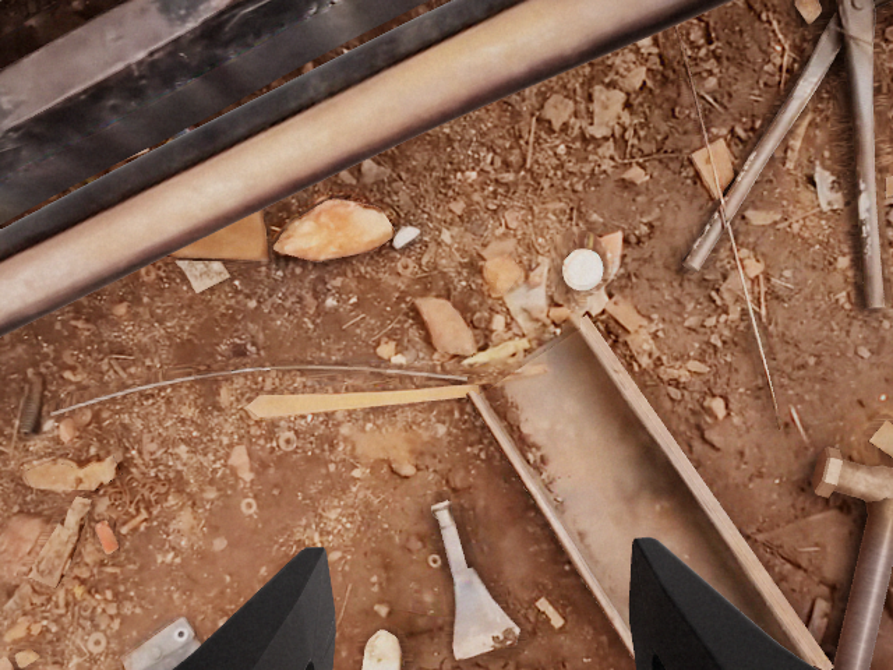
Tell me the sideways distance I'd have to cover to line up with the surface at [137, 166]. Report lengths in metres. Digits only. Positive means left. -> 0.099
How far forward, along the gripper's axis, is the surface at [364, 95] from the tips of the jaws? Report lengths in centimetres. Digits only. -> 14.9
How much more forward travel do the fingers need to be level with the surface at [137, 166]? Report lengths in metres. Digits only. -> 0.160
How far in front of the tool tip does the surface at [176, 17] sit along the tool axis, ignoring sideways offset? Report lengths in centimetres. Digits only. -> 21.0
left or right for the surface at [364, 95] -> left
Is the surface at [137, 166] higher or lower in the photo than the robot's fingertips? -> Higher
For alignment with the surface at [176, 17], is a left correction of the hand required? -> Yes
